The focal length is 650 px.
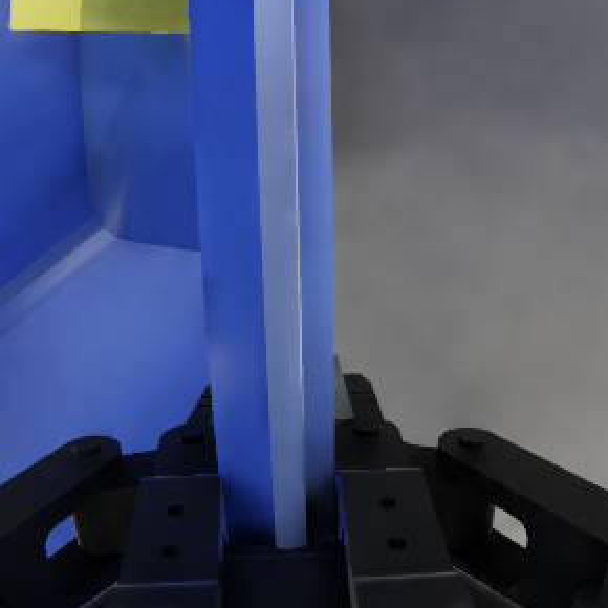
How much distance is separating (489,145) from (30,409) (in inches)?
8.30

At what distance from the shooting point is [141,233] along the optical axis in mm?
301

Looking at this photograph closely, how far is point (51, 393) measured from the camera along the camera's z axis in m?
0.258

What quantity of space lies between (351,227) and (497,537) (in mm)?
173

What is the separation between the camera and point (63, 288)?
30.9 centimetres

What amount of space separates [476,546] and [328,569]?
42 mm

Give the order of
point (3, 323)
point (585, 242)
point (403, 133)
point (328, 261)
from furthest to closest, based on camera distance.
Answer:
1. point (3, 323)
2. point (403, 133)
3. point (585, 242)
4. point (328, 261)

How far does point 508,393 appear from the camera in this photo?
9.40 inches

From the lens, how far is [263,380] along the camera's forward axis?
0.266 ft

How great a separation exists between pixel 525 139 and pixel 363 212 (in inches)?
2.96

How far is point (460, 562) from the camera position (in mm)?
106

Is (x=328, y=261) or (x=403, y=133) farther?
(x=403, y=133)

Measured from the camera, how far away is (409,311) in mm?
259

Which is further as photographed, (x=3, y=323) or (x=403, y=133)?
(x=3, y=323)

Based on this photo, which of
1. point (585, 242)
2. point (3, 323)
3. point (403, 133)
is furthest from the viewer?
point (3, 323)

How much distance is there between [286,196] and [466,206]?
0.168 metres

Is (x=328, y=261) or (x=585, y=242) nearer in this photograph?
(x=328, y=261)

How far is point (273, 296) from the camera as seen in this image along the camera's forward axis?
78mm

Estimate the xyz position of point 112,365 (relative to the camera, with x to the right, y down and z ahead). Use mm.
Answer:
(-77, 24, 251)

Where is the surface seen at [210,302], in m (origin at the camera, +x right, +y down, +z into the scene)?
(-0.012, 0.000, 0.084)

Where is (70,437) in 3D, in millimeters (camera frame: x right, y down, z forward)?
(-90, 50, 235)

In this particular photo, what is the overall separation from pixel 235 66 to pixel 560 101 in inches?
6.36

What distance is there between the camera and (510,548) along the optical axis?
10.9 cm
